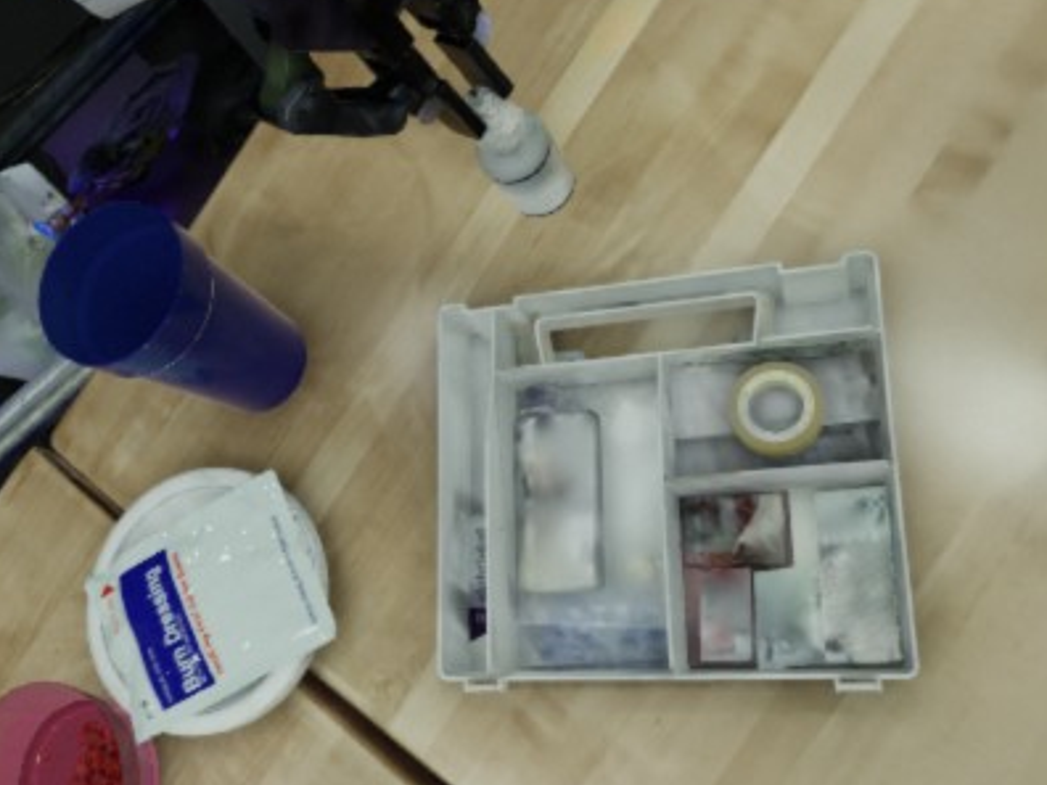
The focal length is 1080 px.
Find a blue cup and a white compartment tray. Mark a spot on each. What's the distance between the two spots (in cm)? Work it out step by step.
Blue cup: pixel (152, 329), depth ≈ 63.1 cm
White compartment tray: pixel (606, 461), depth ≈ 58.5 cm
Difference across the image ≈ 26.9 cm
Depth difference = 63.1 - 58.5 = 4.6 cm
Distance = sqrt(difference across the image^2 + depth difference^2) = sqrt(26.9^2 + 4.6^2) = 27.3 cm
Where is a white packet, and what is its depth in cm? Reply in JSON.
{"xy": [178, 651], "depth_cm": 61.4}
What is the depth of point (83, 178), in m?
0.990
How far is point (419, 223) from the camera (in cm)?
66.2
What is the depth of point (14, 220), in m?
0.915
